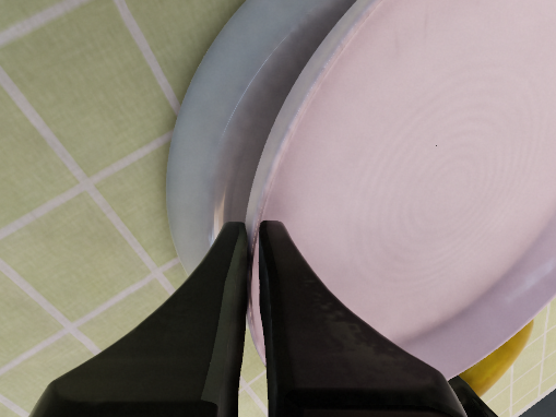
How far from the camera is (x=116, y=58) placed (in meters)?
0.127

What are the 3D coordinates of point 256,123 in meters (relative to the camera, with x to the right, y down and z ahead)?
(-0.007, -0.027, 0.132)

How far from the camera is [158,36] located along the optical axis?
13.0 centimetres

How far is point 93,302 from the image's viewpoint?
160 millimetres

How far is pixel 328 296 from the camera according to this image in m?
0.075

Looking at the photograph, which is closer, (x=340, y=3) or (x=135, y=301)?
(x=340, y=3)

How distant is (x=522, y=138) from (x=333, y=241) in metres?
0.087

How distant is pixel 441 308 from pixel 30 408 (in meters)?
0.189

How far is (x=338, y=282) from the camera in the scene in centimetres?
15.7

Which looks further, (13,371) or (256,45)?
(13,371)

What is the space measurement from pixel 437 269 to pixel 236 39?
126 millimetres

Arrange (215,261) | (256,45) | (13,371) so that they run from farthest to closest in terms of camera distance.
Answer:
(13,371) → (256,45) → (215,261)

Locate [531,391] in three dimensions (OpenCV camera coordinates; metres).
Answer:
(0.260, 0.189, 0.439)

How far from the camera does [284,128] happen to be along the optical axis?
9.3 cm

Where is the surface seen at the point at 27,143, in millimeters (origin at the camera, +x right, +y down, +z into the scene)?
(-77, -20, 125)

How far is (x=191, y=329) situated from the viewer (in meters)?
0.064

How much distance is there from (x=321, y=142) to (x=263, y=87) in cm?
2.5

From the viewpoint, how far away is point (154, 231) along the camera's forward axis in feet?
0.523

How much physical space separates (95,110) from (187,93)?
0.097 ft

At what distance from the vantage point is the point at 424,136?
14.2cm

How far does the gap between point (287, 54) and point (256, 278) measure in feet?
0.228

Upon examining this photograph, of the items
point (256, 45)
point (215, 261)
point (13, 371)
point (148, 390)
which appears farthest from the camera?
point (13, 371)

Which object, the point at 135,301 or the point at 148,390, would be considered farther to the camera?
the point at 135,301
